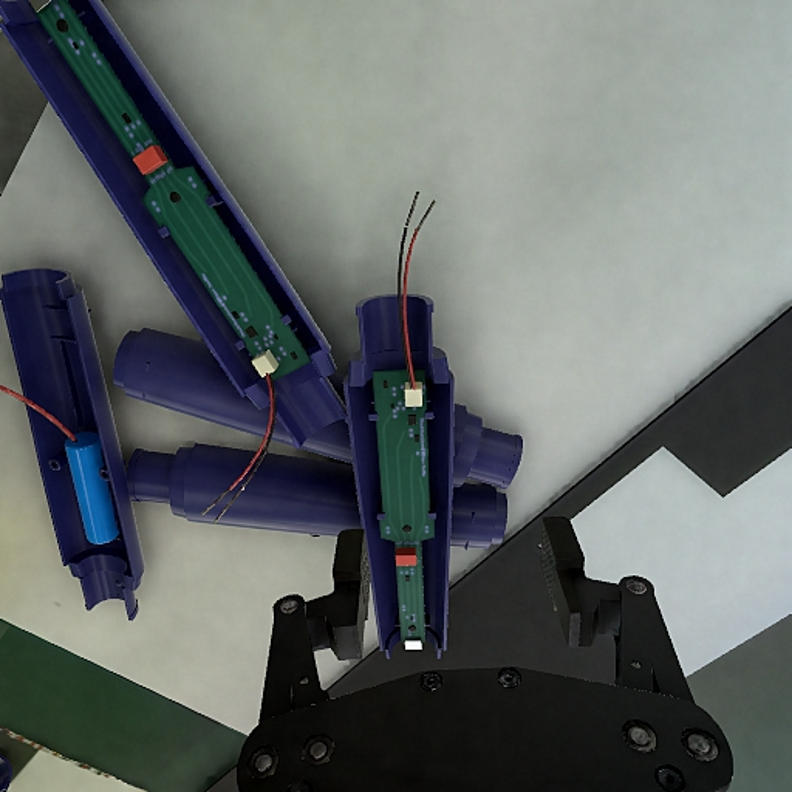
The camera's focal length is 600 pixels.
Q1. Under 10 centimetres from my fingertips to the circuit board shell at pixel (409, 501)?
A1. yes

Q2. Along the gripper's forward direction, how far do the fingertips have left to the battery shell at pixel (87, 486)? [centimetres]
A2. 7.4 centimetres

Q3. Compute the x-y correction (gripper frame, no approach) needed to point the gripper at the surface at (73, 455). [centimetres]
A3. left 15.2 centimetres, down 1.3 centimetres

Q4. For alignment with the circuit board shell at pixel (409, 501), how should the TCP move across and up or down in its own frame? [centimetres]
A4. left 1.3 centimetres, down 2.5 centimetres

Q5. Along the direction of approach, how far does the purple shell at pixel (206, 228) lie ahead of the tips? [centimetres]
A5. 7.1 centimetres

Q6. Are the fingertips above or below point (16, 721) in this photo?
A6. above

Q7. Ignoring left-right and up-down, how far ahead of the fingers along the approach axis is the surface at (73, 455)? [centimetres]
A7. 7.4 centimetres

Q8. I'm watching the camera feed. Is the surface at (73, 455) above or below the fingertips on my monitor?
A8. above

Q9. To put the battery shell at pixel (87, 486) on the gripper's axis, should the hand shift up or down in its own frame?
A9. down

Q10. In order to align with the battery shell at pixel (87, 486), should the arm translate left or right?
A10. left

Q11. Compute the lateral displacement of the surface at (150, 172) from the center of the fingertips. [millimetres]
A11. left 99 millimetres

